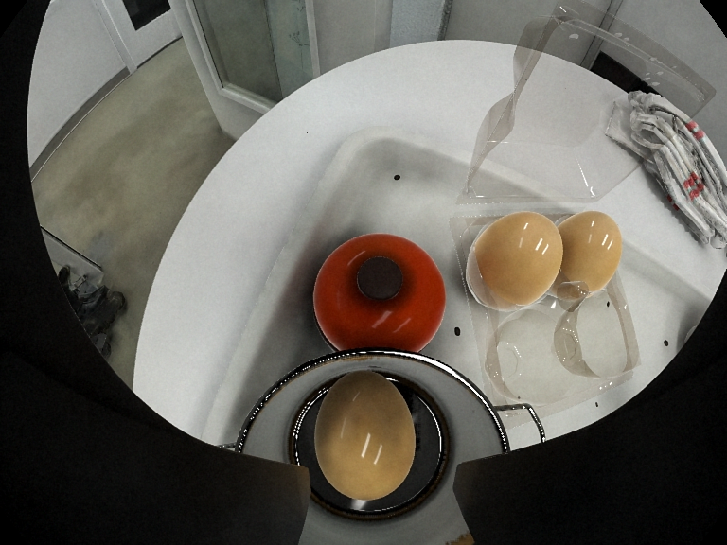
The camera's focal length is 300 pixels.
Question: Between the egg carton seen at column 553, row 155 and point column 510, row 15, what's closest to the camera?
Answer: the egg carton seen at column 553, row 155

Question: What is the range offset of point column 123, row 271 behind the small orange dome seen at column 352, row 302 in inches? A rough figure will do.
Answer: 32 inches

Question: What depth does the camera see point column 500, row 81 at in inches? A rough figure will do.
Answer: 11 inches

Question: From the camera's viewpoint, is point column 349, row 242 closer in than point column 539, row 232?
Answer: no

